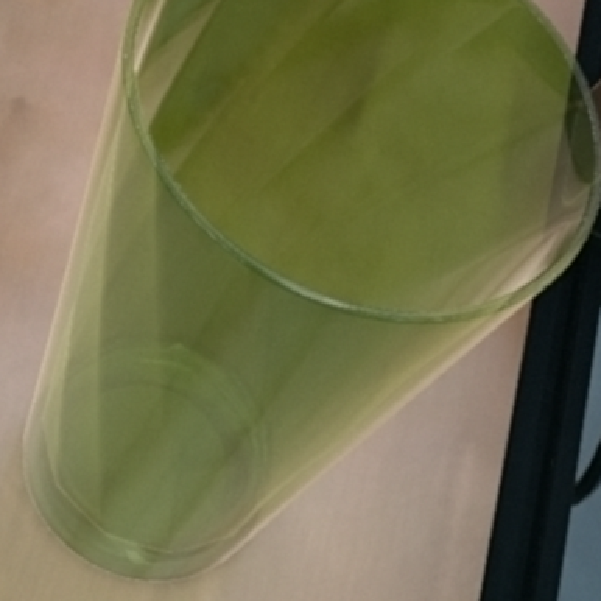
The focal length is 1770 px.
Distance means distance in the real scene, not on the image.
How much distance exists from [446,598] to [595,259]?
11.7 cm

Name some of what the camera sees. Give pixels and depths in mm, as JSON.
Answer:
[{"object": "green clear cup", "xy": [352, 229], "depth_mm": 384}]

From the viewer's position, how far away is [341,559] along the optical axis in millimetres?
438

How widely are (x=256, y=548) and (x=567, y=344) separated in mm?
116

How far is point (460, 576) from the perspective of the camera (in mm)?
446

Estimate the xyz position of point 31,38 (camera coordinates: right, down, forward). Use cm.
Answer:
(-7.4, -7.2, 48.4)

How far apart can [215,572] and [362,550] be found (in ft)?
0.127

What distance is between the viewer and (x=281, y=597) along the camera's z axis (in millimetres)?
428

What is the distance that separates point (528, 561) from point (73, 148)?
0.526ft

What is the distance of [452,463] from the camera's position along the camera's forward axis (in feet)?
1.515

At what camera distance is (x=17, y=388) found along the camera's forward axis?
0.432 m

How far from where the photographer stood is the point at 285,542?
1.428 ft

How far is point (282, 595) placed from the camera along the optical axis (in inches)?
16.86

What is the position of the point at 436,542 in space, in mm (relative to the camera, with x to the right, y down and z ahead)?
(34, 61, 449)

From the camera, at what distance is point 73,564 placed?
415 millimetres
